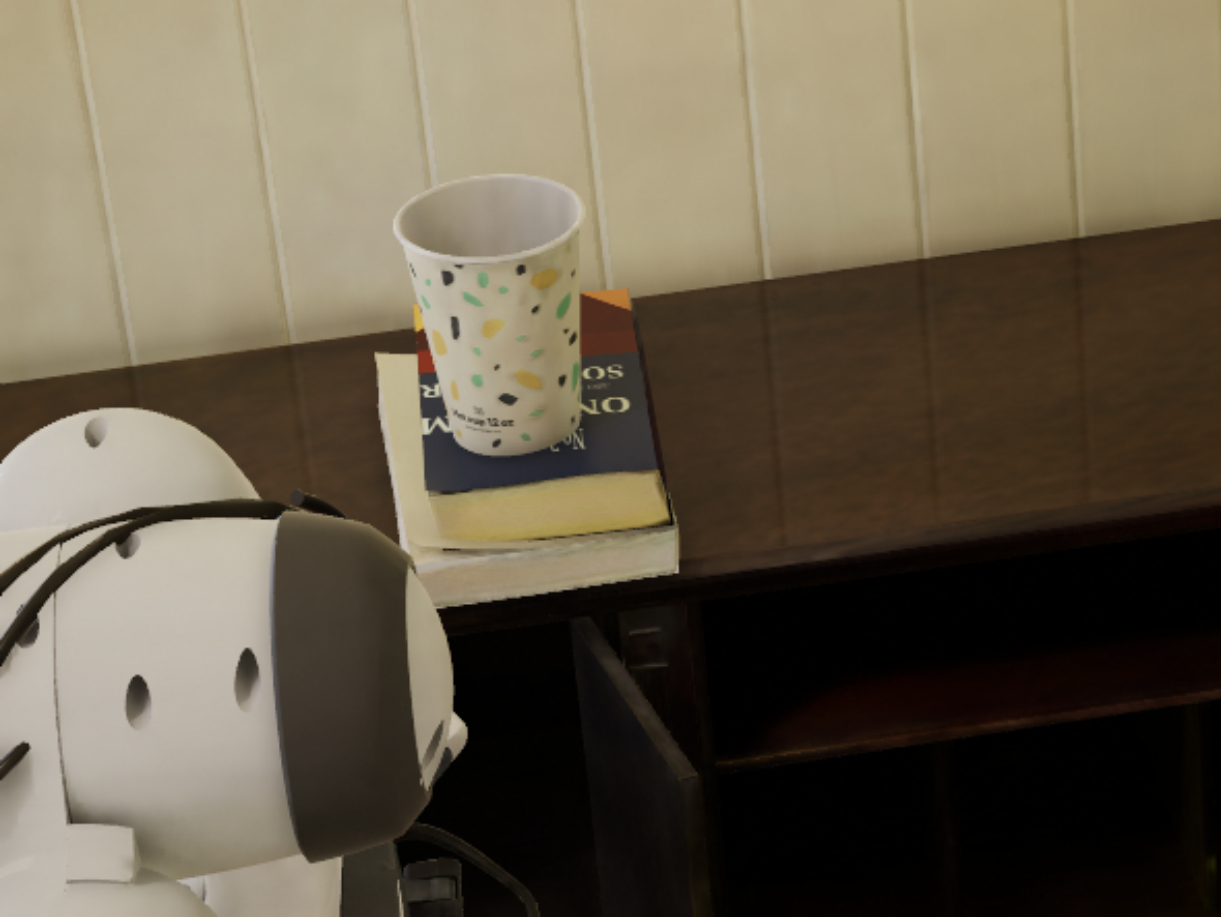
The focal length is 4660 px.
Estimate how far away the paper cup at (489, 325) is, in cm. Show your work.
Actual span ≈ 13.1 cm
Edges: (489, 174), (489, 455)
Apparent span = 455 − 174 = 281 px
Distance from the camera = focal length × actual span ÷ apparent span = 4660 × 13.1 ÷ 281 = 217.2 cm
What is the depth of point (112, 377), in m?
2.37
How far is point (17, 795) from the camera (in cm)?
135.4
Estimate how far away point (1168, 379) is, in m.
2.29
